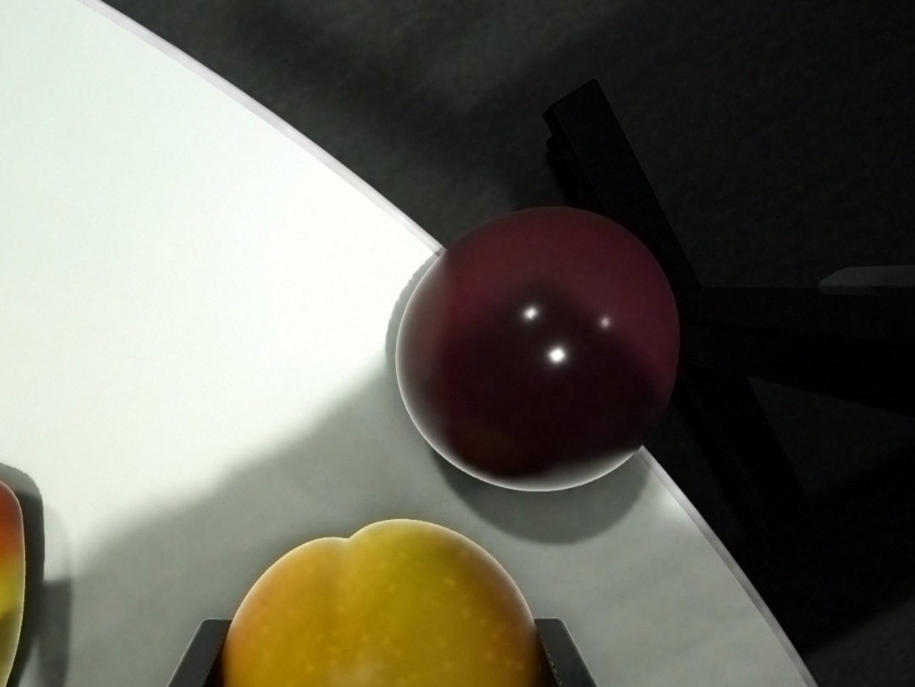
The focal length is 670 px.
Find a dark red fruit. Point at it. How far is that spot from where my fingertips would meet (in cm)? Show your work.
Where the fingertips would meet: at (382, 649), depth ≈ 14.3 cm
Dark red fruit: at (559, 290), depth ≈ 10.7 cm
Ahead = object depth − fingertip depth = 10.7 − 14.3 = -3.6 cm
Right of the fingertips ≈ 2.9 cm
Down from the fingertips ≈ -7.1 cm
Straight-line distance = √(ahead² + right² + down²) = √((-3.6)² + 2.9² + (-7.1)²) = 8.5 cm
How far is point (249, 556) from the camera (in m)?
0.164
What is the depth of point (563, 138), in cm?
74.7
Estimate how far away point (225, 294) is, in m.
0.153
